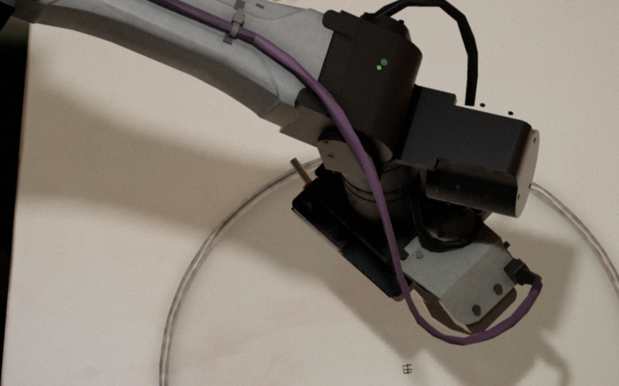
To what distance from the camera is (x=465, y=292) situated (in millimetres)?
1364

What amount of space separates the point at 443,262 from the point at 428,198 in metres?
0.05

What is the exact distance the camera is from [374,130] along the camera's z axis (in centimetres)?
123.1

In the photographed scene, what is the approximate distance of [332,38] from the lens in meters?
1.28

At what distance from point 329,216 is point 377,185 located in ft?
0.65

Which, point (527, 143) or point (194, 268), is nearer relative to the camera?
point (527, 143)

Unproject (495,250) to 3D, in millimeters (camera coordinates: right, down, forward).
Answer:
(121, 38, 1367)

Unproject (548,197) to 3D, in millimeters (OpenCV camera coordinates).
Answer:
(175, 3, 1541)

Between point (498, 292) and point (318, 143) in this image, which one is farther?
point (498, 292)

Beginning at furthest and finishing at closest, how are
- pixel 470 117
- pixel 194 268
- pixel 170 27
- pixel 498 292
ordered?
pixel 194 268 → pixel 498 292 → pixel 470 117 → pixel 170 27

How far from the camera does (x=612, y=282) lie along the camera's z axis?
1.52 m

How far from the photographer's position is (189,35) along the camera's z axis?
120.7 centimetres

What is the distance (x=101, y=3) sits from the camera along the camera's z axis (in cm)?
119.4

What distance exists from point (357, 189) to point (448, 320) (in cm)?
17.1

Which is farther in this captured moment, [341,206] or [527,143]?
[341,206]

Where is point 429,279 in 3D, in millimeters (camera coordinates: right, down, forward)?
(78, 57, 1368)

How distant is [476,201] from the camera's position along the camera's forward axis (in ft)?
4.26

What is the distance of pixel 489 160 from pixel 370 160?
7.5 centimetres

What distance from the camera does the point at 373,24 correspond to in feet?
4.08

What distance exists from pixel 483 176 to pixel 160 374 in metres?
0.35

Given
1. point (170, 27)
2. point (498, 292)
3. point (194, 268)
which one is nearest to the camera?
point (170, 27)

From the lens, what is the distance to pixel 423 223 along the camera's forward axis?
4.567ft

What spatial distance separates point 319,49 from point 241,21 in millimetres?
51
